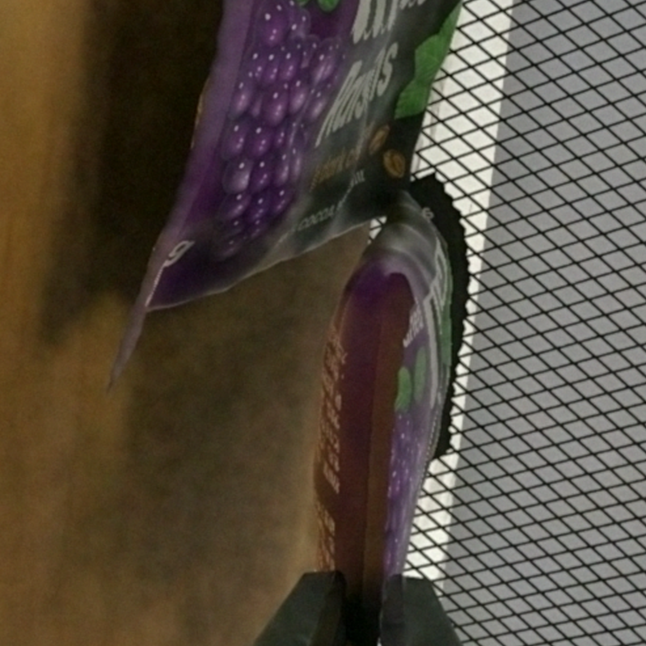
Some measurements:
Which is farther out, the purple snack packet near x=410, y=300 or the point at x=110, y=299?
The point at x=110, y=299
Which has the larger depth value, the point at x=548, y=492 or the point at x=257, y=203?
The point at x=548, y=492
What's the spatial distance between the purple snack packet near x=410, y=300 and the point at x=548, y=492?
Roughly 38.8 cm
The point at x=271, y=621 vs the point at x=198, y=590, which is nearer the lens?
The point at x=271, y=621
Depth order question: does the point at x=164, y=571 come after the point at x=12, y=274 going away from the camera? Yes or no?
Yes
